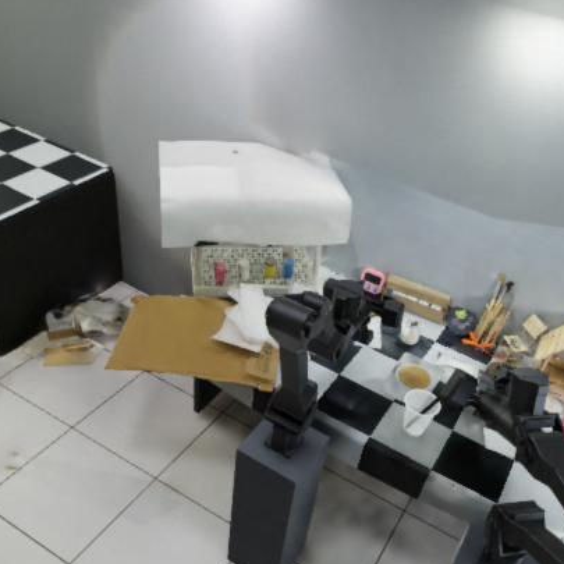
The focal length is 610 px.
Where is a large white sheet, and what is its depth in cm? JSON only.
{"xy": [233, 173], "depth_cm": 149.7}
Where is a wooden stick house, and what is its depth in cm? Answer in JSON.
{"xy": [556, 365], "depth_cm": 152.6}
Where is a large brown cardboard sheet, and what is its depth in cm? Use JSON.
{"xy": [152, 340], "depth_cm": 144.0}
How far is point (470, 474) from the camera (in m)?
1.246
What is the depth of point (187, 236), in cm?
139.8
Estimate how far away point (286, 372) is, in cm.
108.9
